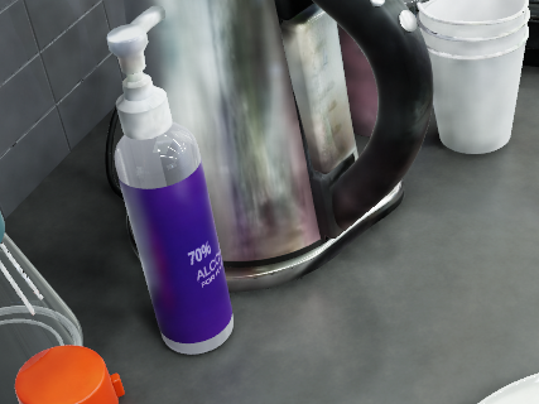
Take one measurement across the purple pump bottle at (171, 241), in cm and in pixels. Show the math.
Actual size ≈ 4.6 cm
Edges: (137, 251), (215, 230)
Size in pixels = √((215 − 137)² + (251 − 230)²) = 81 px
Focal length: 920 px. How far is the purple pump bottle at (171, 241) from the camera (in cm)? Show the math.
Distance = focal length × actual size / size in pixels = 920 × 4.6 / 81 = 52.2 cm
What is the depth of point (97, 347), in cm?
58.6
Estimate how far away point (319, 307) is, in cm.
59.2
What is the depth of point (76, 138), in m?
0.78
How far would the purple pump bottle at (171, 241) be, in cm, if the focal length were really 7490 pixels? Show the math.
Distance = focal length × actual size / size in pixels = 7490 × 4.6 / 81 = 425.4 cm
